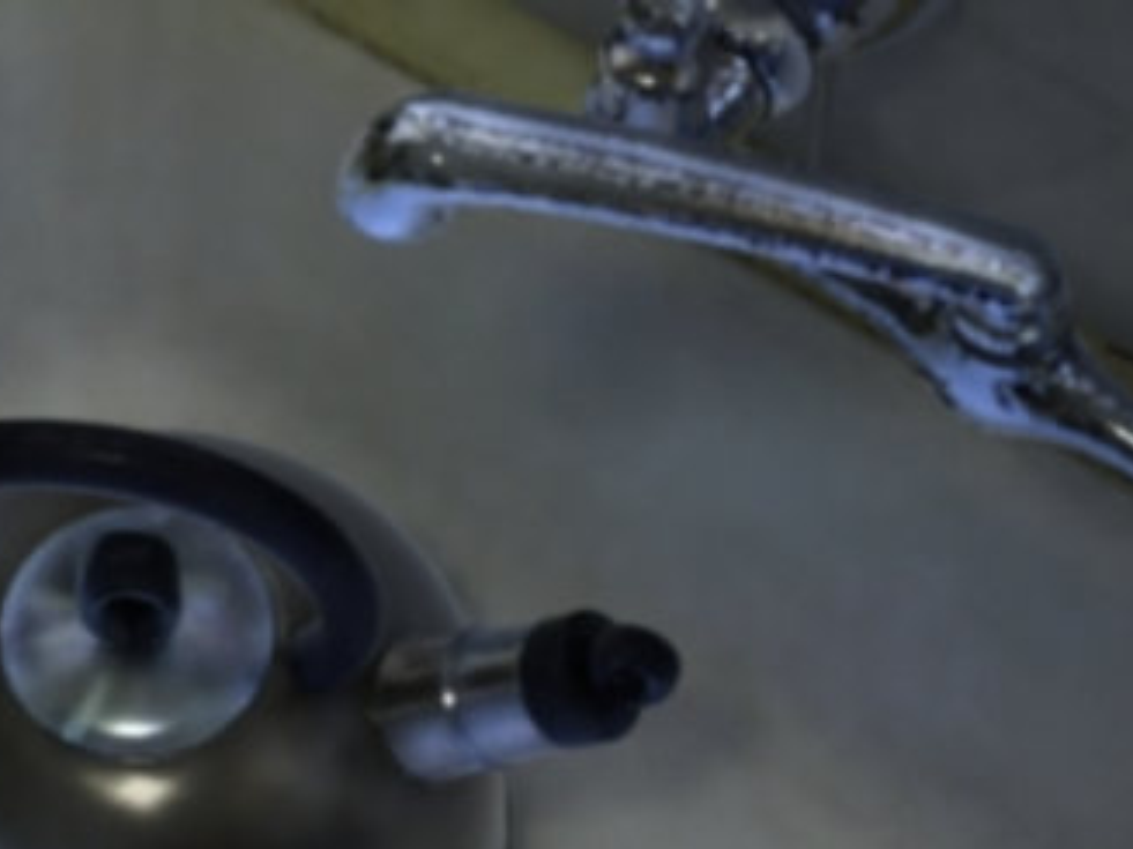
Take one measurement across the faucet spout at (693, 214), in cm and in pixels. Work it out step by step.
True span ≈ 16.7 cm
Endpoints: (347, 151), (1066, 282)
Span in the image = sqrt((1066 - 347)^2 + (282 - 151)^2) = 731 px
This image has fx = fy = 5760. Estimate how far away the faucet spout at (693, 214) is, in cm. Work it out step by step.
Distance = focal length * true span / span in the image = 5760 * 16.7 / 731 = 131.6 cm
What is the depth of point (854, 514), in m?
1.566
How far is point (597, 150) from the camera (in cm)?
131.0
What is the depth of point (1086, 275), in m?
1.482
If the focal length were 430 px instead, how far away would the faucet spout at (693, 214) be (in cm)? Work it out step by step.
Distance = focal length * true span / span in the image = 430 * 16.7 / 731 = 9.8 cm
